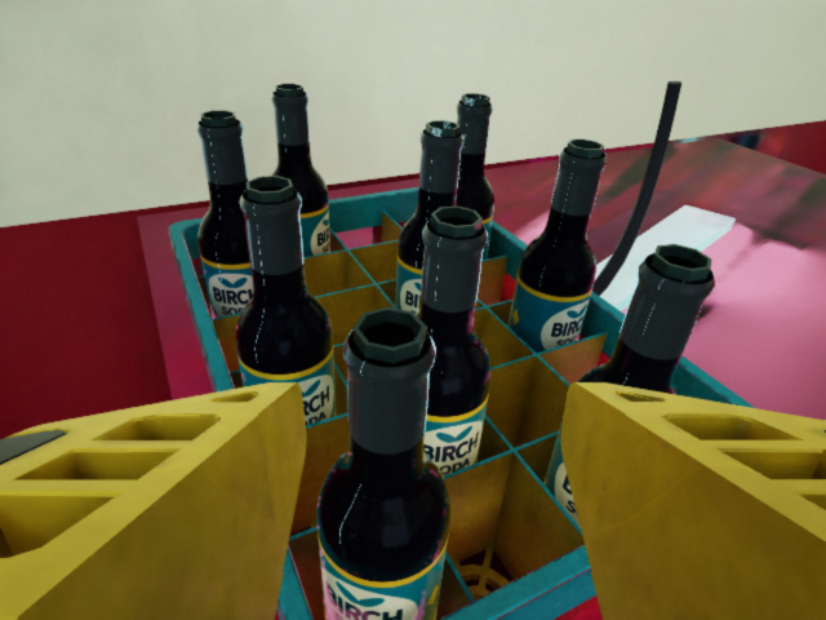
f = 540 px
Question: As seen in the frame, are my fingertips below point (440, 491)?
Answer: no

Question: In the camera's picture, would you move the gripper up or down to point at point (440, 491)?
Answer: down

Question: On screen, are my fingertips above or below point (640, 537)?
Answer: above

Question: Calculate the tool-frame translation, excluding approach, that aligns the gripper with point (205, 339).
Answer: left by 0.132 meters; down by 0.106 meters

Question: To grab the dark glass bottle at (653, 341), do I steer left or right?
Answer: right

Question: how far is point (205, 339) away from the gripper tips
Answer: 0.273 meters

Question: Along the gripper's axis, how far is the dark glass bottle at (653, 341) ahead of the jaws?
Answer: 0.113 meters

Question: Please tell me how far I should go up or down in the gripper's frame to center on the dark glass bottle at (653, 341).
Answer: down by 0.050 meters

